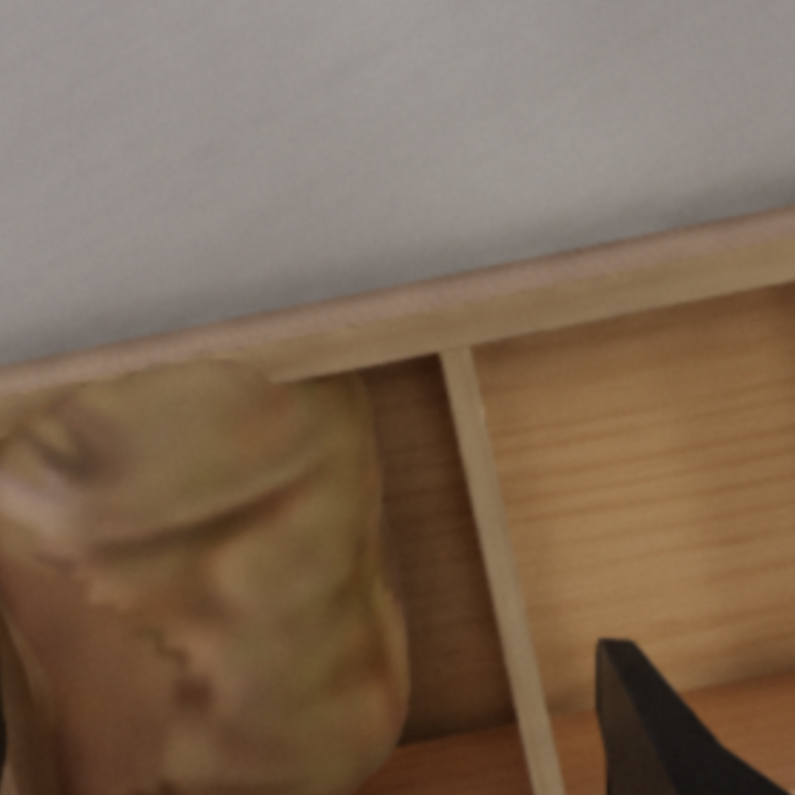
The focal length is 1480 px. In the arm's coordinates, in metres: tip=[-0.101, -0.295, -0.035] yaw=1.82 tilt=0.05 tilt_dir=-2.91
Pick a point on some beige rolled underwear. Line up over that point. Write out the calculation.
Beige rolled underwear: pixel (252, 665)
Spot straight below the gripper: (309, 618)
Offset right in the image: about -0.008 m
Offset up in the image: about -0.005 m
Image right, in the arm's axes = (cos(yaw), sin(yaw)) = (cos(1.82), sin(1.82)) = (-0.247, 0.969)
Image up, in the arm's axes = (-sin(yaw), cos(yaw)) = (-0.969, -0.247)
Move = offset right * image right + offset up * image up = -0.008 * (-0.247, 0.969) + (-0.005) * (-0.969, -0.247) = (0.007, -0.007) m
New position = tip + move = (-0.101, -0.295) + (0.007, -0.007) = (-0.094, -0.302) m
Distance to move = sqrt(0.007^2 + (-0.007)^2) = 0.010 m
Lined up before moving (within 0.02 m)? 0.010 < 0.02, so yes
